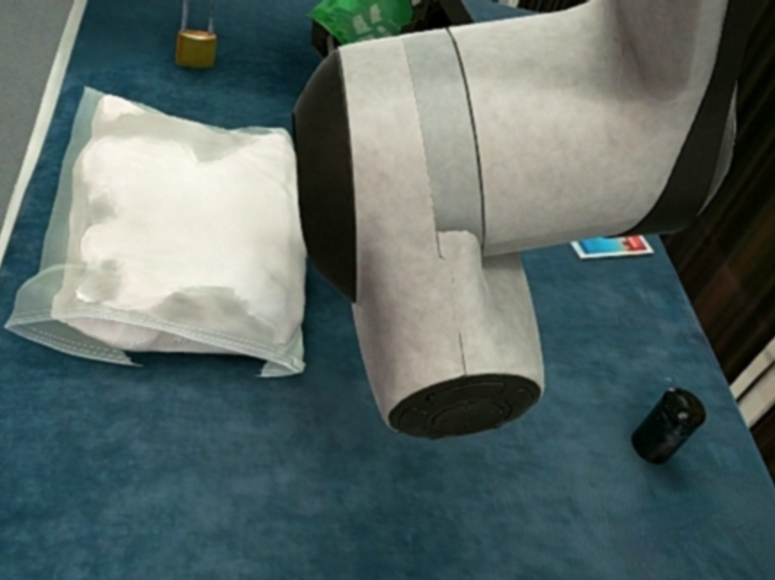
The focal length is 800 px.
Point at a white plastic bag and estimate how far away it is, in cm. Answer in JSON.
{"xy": [63, 272], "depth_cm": 55.3}
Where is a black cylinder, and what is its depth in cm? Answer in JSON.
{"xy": [656, 446], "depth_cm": 62.4}
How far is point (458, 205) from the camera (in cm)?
30.1
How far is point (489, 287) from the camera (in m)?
0.347
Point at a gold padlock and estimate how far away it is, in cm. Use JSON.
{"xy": [197, 50], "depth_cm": 81.0}
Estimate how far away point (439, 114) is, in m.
0.292
